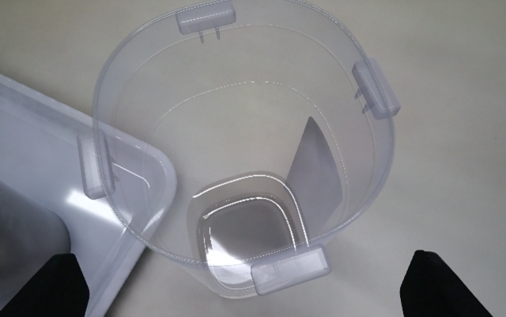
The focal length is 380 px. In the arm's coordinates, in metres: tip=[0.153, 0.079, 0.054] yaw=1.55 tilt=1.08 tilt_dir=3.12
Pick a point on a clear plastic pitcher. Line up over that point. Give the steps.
Clear plastic pitcher: pixel (232, 127)
Going straight down, the gripper lands at: (245, 280)
Error right in the picture ≈ -0.007 m
Error up in the picture ≈ 0.073 m
Picture right, in the arm's axes = (cos(yaw), sin(yaw)) = (cos(1.55), sin(1.55)) = (0.021, 1.000)
Picture up, in the arm's axes = (-sin(yaw), cos(yaw)) = (-1.000, 0.021)
Move = error right · picture right + error up · picture up = -0.007 · (0.021, 1.000) + 0.073 · (-1.000, 0.021) = (-0.073, -0.005) m
Goal = tip + move = (0.153, 0.079) + (-0.073, -0.005) = (0.080, 0.074) m
Distance to move = √((-0.073)² + (-0.005)²) = 0.073 m
Lined up already (within 0.02 m)? 0.073 ≥ 0.02, so no
